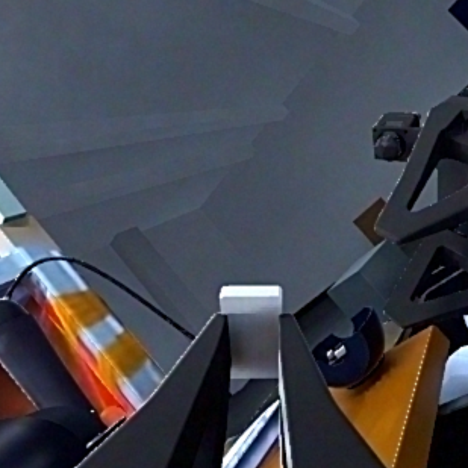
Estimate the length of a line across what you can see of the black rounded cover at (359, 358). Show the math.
Physical span ≈ 5.1 cm
Opposite edges: (343, 337), (372, 375)
Span in the image = sqrt((372 - 343)^2 + (375 - 337)^2) = 48 px
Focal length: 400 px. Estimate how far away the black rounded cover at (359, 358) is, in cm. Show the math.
Depth = focal length * physical span / span in the image = 400 * 5.1 / 48 = 42.5 cm
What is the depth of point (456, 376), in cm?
49.6
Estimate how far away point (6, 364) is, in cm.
36.8
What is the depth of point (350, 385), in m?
0.407
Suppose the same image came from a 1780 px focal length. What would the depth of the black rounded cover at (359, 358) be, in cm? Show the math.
Depth = focal length * physical span / span in the image = 1780 * 5.1 / 48 = 189.1 cm
